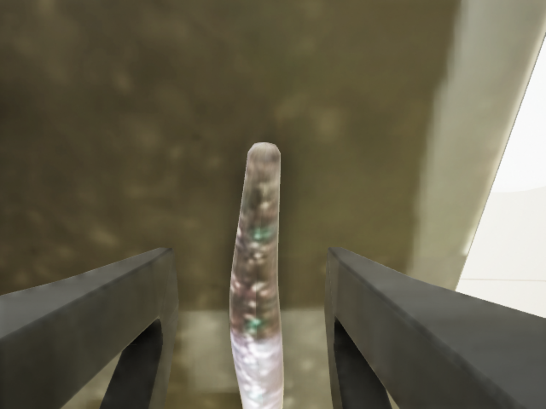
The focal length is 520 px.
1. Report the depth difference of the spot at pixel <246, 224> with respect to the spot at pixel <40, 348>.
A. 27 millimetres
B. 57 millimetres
B
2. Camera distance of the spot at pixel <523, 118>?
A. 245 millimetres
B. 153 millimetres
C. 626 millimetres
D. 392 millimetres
C
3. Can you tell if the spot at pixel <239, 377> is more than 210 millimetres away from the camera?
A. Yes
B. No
B
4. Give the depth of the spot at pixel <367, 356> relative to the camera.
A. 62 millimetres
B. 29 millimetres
A
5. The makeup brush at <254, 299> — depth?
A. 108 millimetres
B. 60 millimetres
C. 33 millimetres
A
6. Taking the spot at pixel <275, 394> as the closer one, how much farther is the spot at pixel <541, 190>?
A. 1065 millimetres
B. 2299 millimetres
A
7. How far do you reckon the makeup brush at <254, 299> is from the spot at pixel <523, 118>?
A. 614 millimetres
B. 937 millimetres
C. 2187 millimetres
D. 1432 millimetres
A
